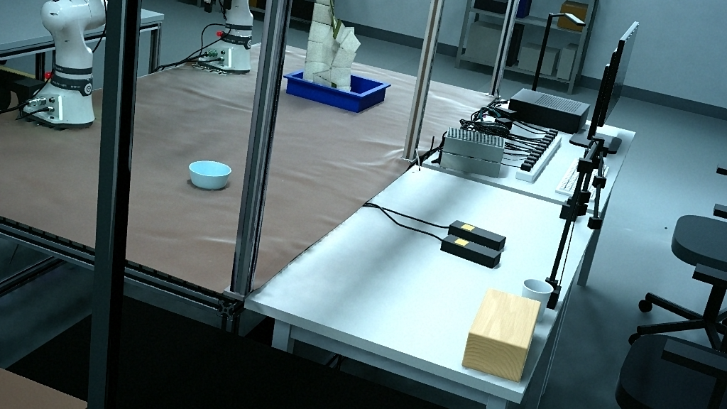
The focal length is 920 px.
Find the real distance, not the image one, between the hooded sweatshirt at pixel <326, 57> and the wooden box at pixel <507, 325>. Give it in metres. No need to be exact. 1.9 metres.
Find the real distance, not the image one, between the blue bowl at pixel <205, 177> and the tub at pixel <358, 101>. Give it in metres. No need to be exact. 1.1 metres.
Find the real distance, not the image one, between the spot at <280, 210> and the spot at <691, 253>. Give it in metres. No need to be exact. 1.8 metres.
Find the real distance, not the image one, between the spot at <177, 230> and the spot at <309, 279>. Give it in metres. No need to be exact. 0.4 metres.
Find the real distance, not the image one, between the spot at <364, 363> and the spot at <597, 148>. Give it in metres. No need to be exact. 1.3 metres.
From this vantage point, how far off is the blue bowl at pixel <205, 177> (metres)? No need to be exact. 2.6 metres.
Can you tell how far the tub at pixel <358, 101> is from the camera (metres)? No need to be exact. 3.5 metres.
